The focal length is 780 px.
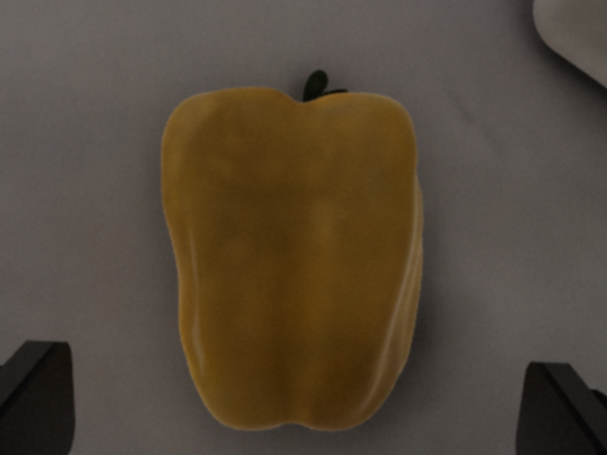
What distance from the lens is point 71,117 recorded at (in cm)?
24.4

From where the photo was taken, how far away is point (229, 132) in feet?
0.59

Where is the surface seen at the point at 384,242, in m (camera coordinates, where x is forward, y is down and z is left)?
(0.185, 0.004, -0.019)

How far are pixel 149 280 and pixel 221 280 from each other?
6.3cm

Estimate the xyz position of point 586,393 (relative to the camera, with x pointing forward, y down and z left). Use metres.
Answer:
(0.128, 0.028, -0.048)

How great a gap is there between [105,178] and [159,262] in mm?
30

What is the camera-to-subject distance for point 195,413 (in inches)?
9.49

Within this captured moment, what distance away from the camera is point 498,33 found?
0.801ft

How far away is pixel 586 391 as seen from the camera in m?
0.13

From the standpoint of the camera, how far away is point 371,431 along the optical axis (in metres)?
0.24

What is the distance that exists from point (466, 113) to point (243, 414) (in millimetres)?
116

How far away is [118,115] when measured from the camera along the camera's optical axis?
0.24 meters

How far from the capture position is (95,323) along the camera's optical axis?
0.24 metres

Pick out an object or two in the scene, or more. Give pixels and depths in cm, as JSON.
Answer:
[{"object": "yellow bell pepper", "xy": [275, 314], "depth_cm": 18.7}]
